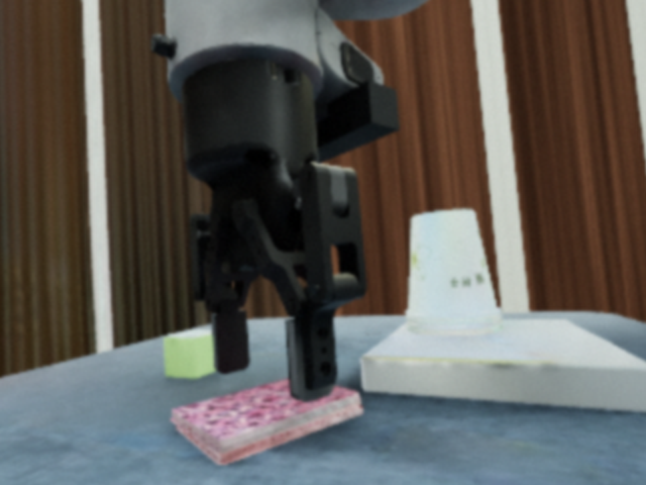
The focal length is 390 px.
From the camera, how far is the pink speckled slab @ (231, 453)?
16.4cm
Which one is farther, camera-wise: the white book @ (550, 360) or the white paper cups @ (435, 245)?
the white paper cups
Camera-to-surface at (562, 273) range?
108.1cm
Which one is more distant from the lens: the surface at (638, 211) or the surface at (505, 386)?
the surface at (638, 211)
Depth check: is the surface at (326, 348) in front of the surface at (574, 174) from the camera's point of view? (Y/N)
Y
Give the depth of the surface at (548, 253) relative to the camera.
107.3cm
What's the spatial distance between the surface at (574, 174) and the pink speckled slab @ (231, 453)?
123.0cm
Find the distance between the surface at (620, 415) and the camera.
20.2cm
